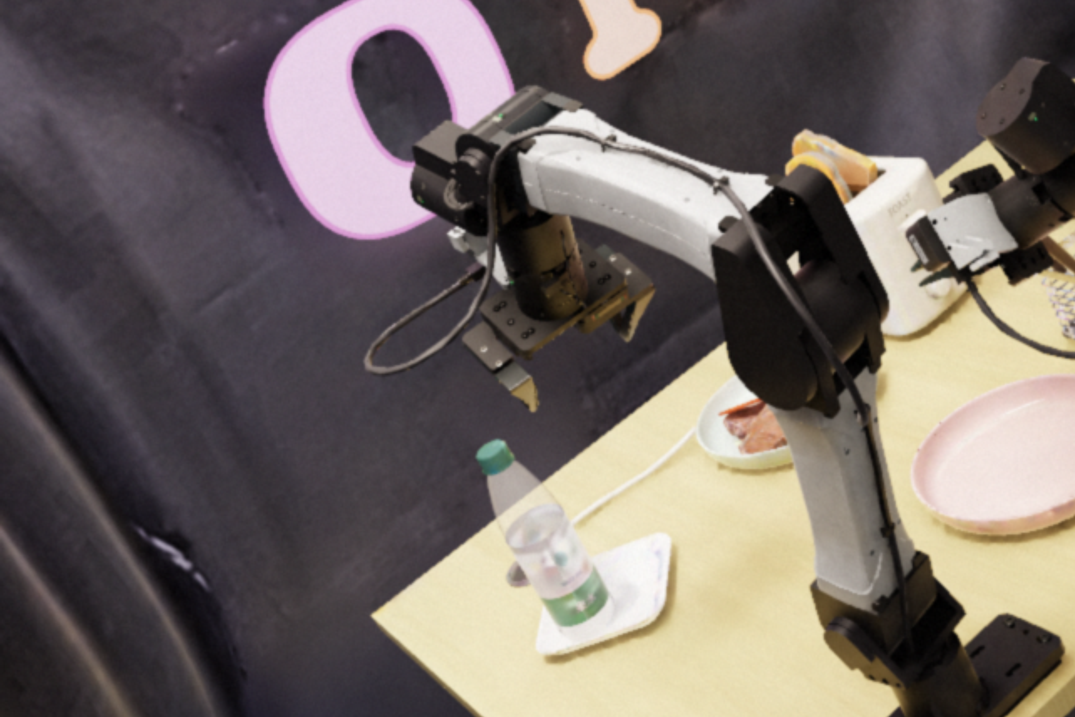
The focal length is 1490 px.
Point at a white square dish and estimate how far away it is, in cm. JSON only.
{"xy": [643, 598], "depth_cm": 146.9}
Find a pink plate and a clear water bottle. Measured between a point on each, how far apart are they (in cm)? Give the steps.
Pink plate: pixel (1047, 443), depth ~ 138.4 cm
Clear water bottle: pixel (540, 546), depth ~ 140.0 cm
Difference across the image ~ 48.2 cm
Depth difference = 140.0 - 138.4 = 1.6 cm
Distance = sqrt(difference across the image**2 + depth difference**2) = sqrt(48.2**2 + 1.6**2) = 48.2 cm
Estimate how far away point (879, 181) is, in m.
1.643
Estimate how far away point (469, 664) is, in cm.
151.7
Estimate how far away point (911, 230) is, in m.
1.197
